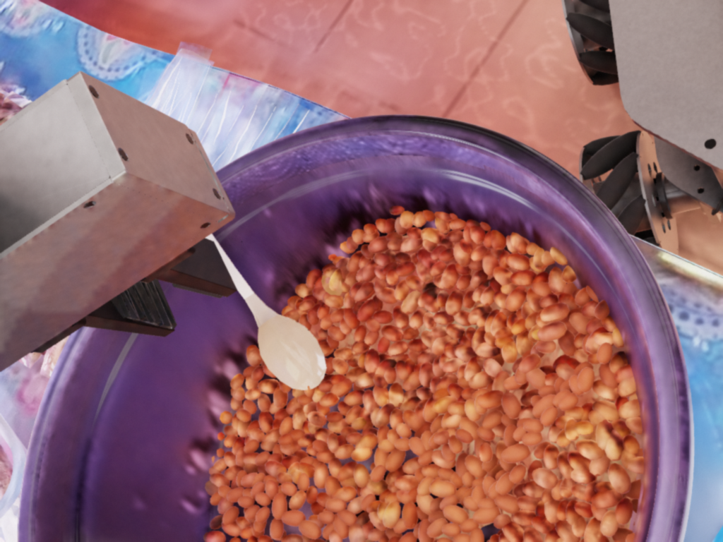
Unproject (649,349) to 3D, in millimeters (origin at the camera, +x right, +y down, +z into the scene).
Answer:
(118, 32, 481)

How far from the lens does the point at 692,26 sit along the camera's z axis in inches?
52.45

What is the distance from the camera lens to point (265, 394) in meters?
0.680

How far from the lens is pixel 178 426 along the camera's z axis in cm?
66.9

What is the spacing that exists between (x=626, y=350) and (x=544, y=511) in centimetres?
8.9

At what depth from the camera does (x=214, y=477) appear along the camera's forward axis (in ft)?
2.206

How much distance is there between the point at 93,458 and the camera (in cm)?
63.5

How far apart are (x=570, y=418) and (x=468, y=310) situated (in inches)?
4.15

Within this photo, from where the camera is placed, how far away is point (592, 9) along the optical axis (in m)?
1.620

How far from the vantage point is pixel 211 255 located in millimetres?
563

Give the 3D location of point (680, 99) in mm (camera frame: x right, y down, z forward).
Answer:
(354, -190, 1304)

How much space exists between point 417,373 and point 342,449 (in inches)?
2.25

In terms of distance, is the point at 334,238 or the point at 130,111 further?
the point at 334,238

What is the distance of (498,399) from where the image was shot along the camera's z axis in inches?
22.54

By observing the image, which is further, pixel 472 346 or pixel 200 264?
pixel 472 346

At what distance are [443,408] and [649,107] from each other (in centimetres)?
81.0

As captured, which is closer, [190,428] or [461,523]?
[461,523]
